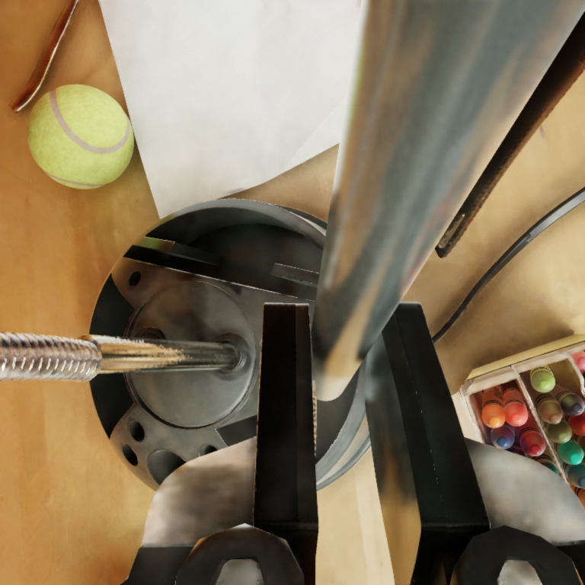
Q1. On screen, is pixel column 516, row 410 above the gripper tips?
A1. No.

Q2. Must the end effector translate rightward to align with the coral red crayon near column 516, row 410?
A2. Yes.

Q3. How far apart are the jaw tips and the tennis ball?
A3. 287 mm.

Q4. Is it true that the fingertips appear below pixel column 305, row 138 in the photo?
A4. Yes.

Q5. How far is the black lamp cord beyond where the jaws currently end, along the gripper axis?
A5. 183 mm.

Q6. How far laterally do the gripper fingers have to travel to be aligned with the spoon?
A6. Left 192 mm.

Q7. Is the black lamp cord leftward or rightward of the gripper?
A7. Right.

